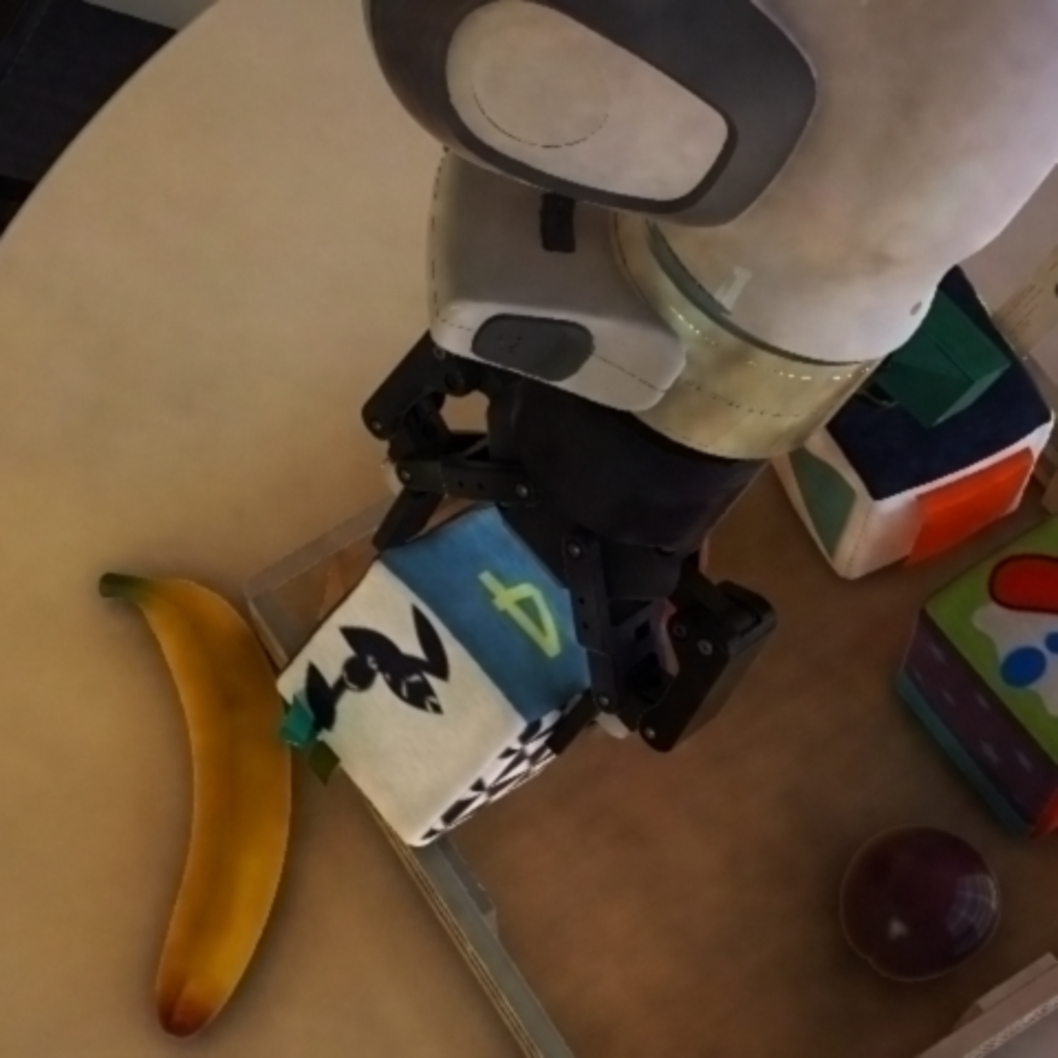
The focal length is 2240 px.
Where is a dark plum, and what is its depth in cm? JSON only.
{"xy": [942, 900], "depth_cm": 76.8}
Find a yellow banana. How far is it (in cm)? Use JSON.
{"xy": [245, 873], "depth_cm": 81.0}
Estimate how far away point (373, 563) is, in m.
0.752
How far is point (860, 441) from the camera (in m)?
0.803
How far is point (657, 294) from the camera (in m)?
0.591
